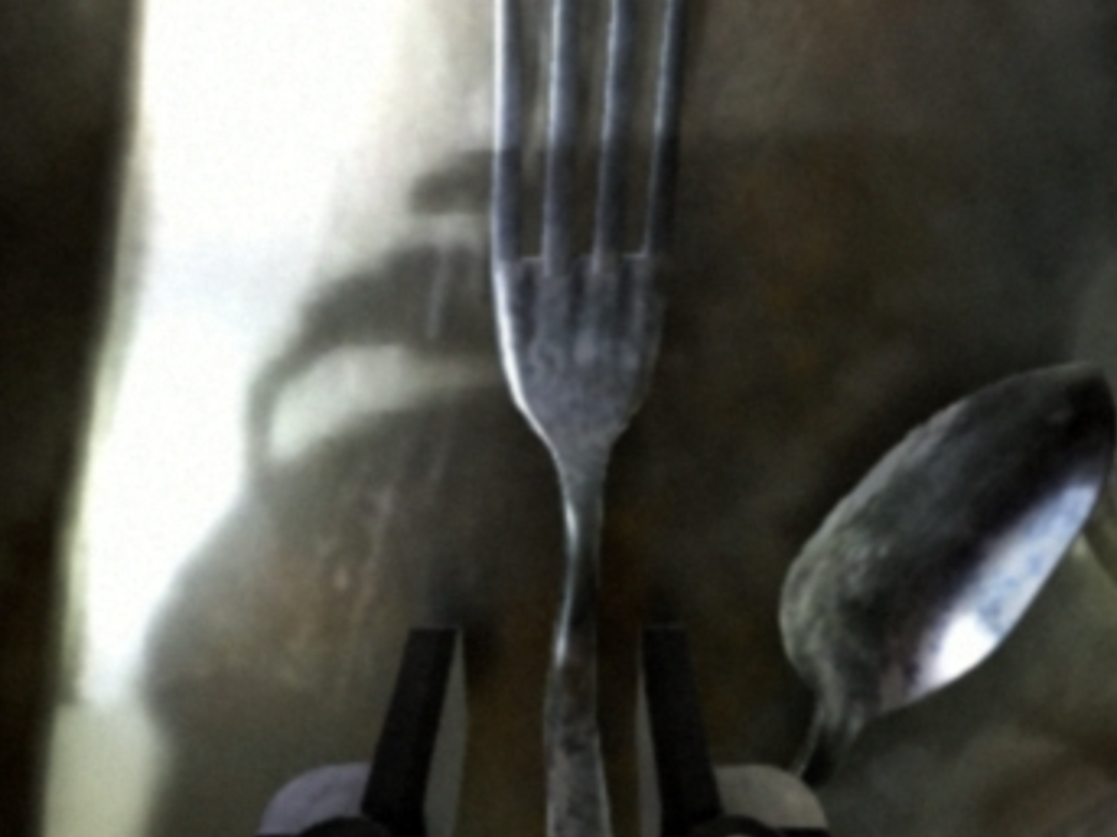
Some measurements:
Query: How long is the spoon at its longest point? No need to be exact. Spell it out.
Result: six centimetres
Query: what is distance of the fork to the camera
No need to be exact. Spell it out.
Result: eleven centimetres
